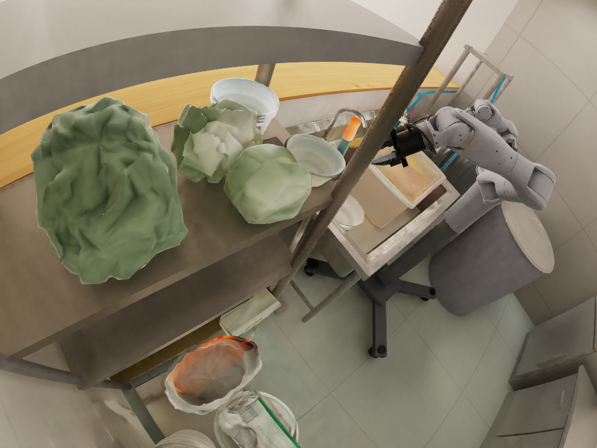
The distance from the camera to the surface at (170,398) comes out to 71.5 cm.
The depth of the lidded cylindrical container at pixel (527,221) is 150.8 cm.
Between the surface at (221,93) and the surface at (128,377), the greater distance from the camera belongs to the surface at (128,377).
The distance from the lidded cylindrical container at pixel (527,221) to the surface at (335,24) is 197.0 cm.
Seen from the camera, the surface at (66,304) lies at a depth of 41.5 cm.
Ranking the surface at (335,24) and the surface at (238,203) by depth, the farther comes out as the surface at (238,203).
The distance from the camera to the surface at (18,108) is 12.4 cm.
